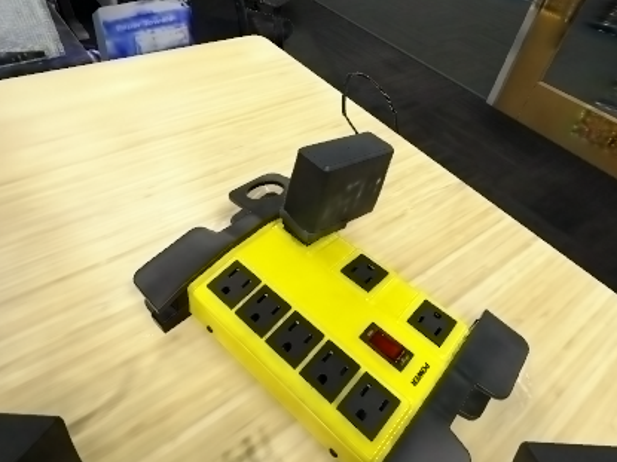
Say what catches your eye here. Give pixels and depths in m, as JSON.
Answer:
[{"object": "yellow power strip", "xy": [283, 284], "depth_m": 0.262}, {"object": "black power adapter", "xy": [350, 181], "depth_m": 0.267}]

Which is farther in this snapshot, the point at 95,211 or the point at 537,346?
the point at 95,211

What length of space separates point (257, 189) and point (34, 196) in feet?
0.66

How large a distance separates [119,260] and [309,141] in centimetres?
24.1

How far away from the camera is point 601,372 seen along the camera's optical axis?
0.937 feet

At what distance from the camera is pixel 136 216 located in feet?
1.15

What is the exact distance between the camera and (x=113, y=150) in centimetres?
40.7

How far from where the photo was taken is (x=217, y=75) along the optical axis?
0.53m

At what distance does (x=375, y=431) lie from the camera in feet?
0.67

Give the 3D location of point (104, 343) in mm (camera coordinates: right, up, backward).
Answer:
(-141, -79, -268)

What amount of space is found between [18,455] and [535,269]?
390 millimetres

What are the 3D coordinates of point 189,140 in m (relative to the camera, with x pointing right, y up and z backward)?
(-0.130, 0.100, -0.430)

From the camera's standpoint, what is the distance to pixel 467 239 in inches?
14.41

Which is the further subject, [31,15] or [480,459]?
[31,15]

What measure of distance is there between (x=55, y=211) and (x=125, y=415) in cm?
20.1

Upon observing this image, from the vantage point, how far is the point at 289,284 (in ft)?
0.86

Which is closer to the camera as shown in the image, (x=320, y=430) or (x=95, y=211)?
(x=320, y=430)

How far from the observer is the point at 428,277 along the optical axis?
33.2cm
